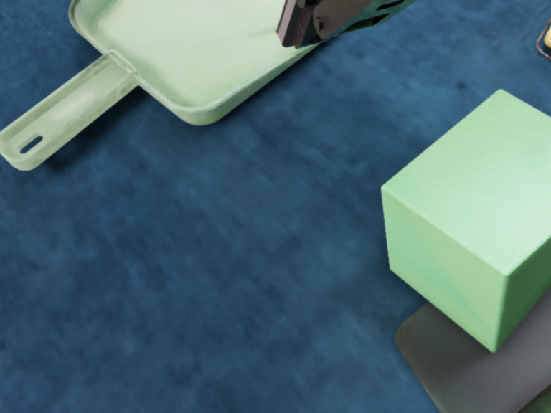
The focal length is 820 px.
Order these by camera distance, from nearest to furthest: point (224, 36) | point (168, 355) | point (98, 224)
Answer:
point (168, 355) → point (98, 224) → point (224, 36)

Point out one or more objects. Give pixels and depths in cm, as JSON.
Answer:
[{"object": "green block", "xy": [496, 169], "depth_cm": 31.6}]

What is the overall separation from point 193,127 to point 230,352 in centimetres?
12.3

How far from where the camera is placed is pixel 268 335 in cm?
37.6

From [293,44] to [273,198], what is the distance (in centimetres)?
8.8

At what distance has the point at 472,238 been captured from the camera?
30.2 centimetres

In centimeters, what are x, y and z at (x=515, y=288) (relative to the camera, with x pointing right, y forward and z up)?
(9.1, 31.3, -3.1)

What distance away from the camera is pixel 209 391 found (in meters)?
0.369

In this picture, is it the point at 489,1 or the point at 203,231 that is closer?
the point at 203,231

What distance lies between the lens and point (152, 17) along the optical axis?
0.462 metres

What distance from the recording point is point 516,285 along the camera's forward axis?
1.018ft

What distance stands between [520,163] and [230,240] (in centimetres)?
14.7

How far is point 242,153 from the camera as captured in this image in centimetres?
41.9

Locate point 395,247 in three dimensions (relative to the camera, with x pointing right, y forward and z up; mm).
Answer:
(52, 354, -17)

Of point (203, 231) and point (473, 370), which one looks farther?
point (203, 231)

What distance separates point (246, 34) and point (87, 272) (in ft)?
0.503

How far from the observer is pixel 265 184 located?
1.343 ft

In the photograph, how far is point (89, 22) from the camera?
0.460m
